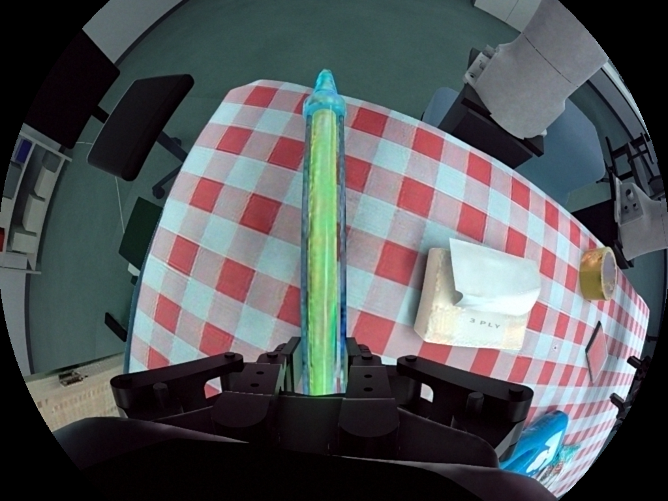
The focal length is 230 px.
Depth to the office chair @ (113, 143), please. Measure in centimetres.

approx. 52.0 cm

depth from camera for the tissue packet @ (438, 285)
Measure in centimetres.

approx. 19.9 cm

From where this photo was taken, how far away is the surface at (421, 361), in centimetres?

approx. 8.3 cm

